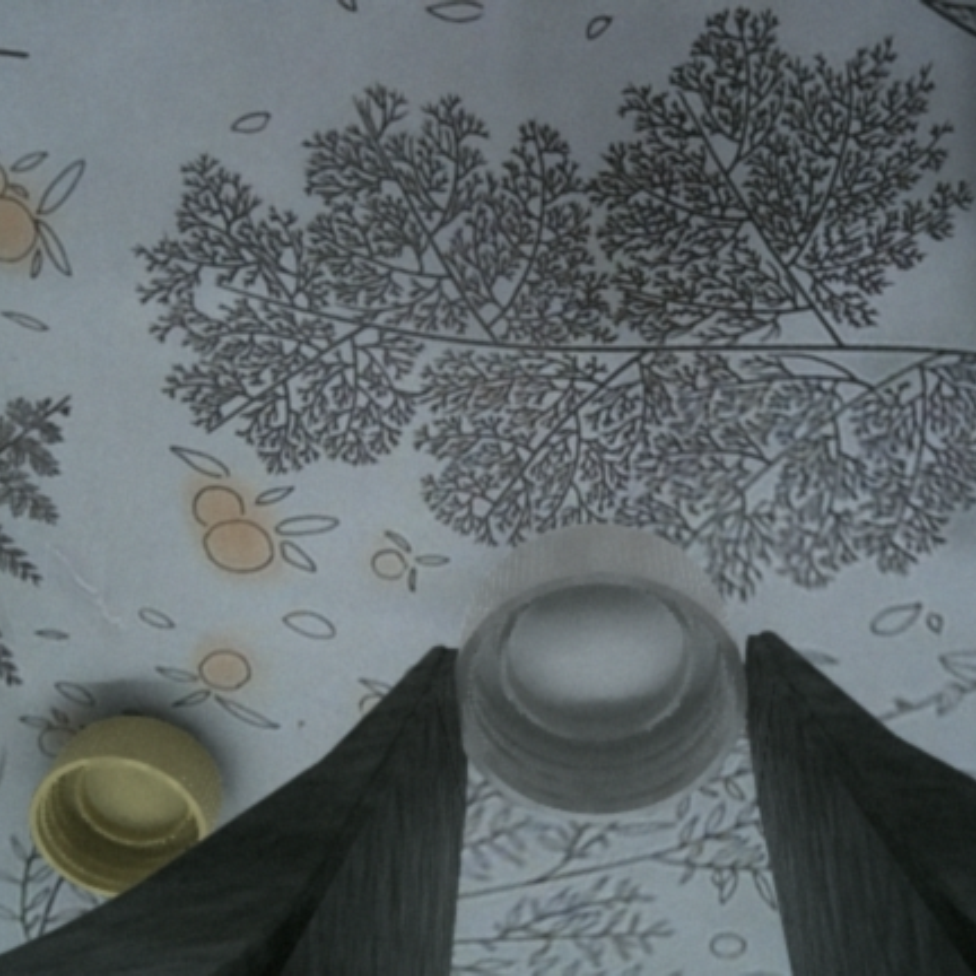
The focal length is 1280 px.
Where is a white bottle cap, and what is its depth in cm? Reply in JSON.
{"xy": [574, 721], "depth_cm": 15.2}
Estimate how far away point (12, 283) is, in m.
0.192
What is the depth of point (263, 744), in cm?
22.6
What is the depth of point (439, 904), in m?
0.122
